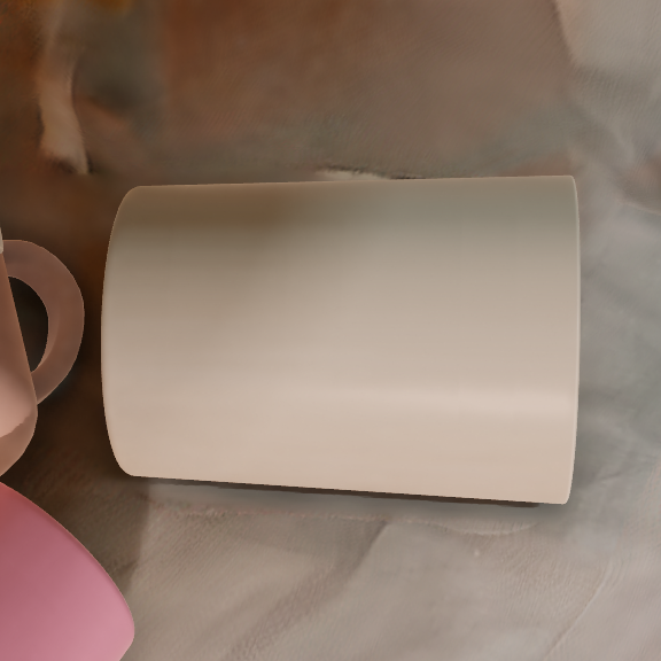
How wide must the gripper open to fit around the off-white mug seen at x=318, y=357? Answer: Around 7.5 centimetres.
